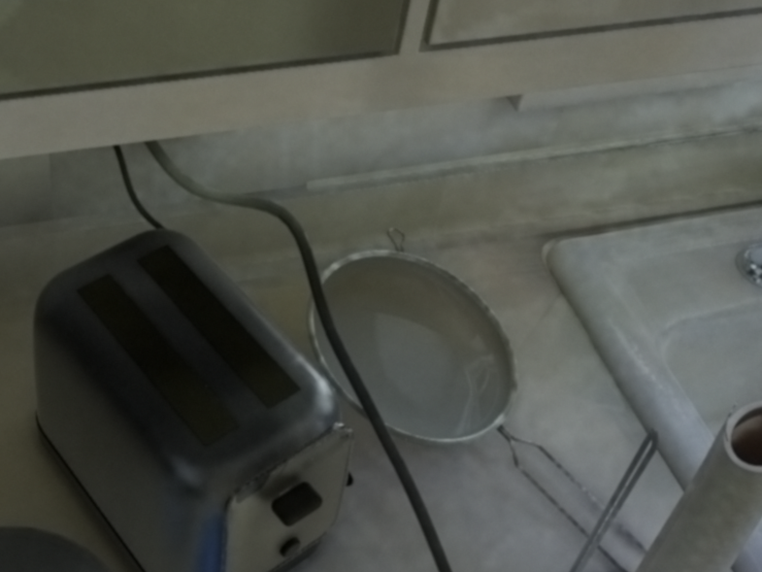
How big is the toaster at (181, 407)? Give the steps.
Real size ~ 28.6 cm
Opposite edges: (77, 263), (295, 566)
Size in the image = sqrt((295 - 77)**2 + (566 - 263)**2) = 373 px
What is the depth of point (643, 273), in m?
1.13
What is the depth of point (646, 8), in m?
0.56
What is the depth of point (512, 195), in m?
1.15
